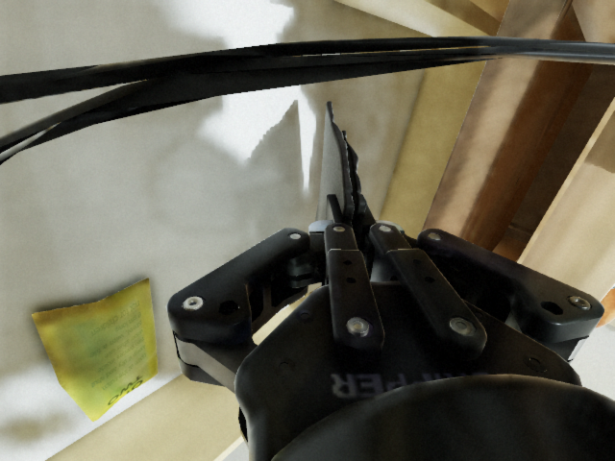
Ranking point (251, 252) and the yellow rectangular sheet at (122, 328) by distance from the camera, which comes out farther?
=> yellow rectangular sheet at (122, 328)
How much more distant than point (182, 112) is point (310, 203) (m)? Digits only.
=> 0.139
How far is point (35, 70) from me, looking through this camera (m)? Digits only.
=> 0.129
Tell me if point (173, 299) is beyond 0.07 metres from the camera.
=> yes
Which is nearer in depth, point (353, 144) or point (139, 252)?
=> point (139, 252)
